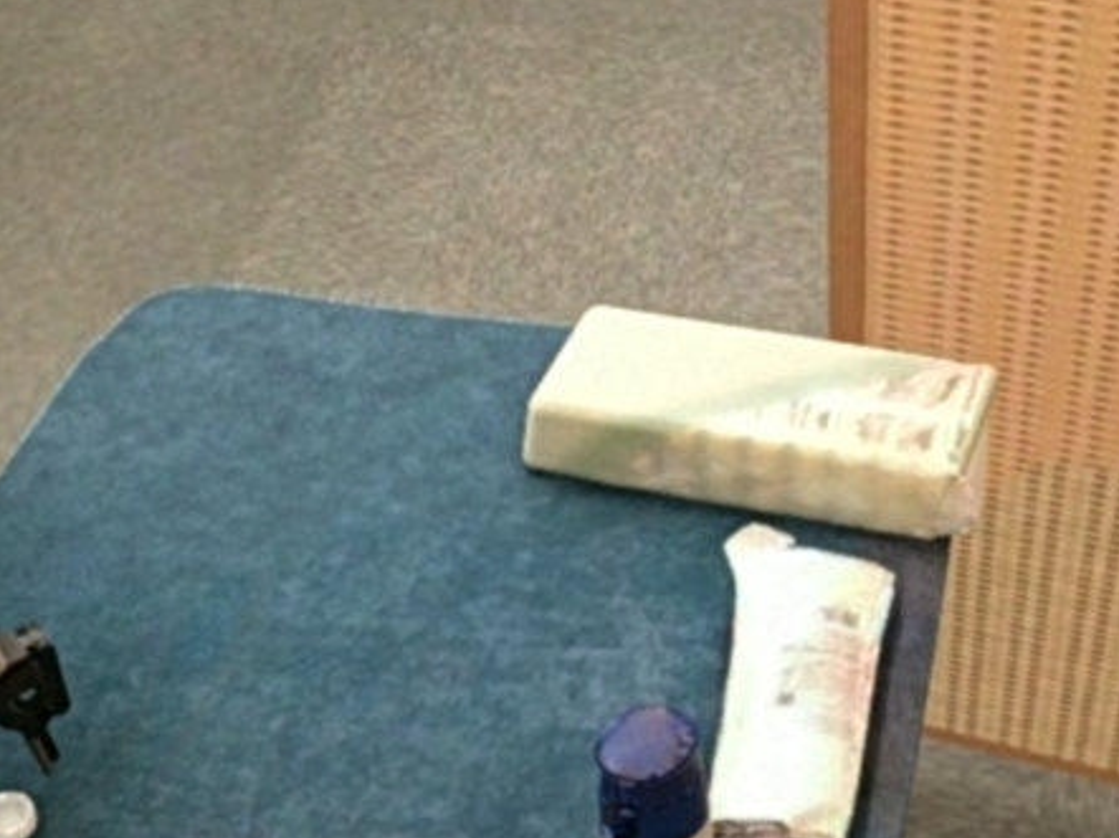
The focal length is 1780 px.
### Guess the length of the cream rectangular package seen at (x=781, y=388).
0.3 metres.

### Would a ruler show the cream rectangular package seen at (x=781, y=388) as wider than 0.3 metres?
Nope.

